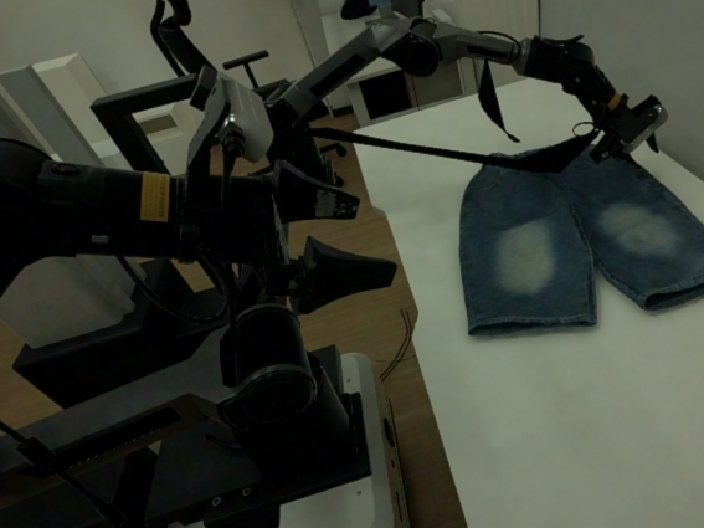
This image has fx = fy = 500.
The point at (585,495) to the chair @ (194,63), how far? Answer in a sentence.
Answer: In the real scene, the point at (585,495) and the chair @ (194,63) are separated by 229.6 centimetres, point to point.
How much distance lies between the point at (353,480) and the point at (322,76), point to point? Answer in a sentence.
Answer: Measured in 3D, the distance from the point at (353,480) to the point at (322,76) is 64.9 centimetres.
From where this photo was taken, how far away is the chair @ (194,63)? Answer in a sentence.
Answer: The chair @ (194,63) is at a depth of 233.5 centimetres.
